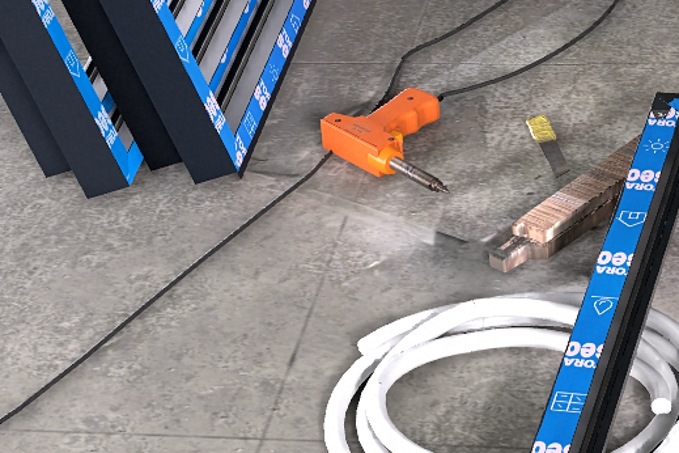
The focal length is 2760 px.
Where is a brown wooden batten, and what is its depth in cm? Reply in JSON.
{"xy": [557, 224], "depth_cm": 255.9}
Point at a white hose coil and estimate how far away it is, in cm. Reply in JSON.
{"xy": [374, 432], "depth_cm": 230.5}
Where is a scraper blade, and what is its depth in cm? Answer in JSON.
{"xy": [551, 151], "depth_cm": 273.0}
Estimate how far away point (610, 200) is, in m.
2.610
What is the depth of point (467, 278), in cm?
254.5
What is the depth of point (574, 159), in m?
2.717
